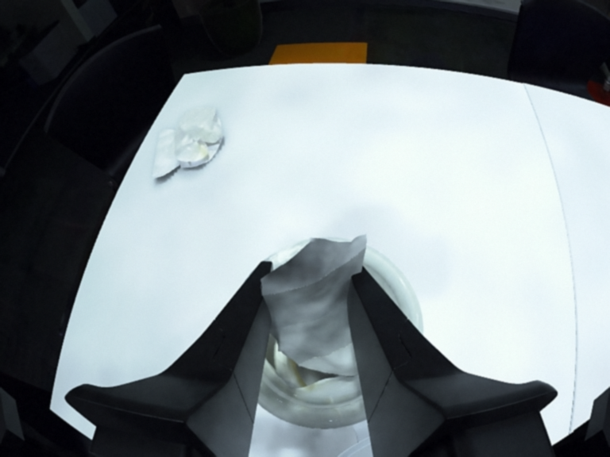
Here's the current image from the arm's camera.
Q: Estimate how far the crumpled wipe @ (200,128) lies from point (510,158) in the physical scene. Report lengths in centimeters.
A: approx. 52.2 cm
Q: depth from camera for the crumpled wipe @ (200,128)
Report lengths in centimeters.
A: approx. 51.9 cm
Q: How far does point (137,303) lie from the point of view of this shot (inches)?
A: approx. 16.2 in
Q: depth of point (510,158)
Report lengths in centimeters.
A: approx. 41.8 cm
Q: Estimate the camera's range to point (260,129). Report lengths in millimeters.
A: approx. 519 mm
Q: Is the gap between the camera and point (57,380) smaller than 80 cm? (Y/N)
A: Y
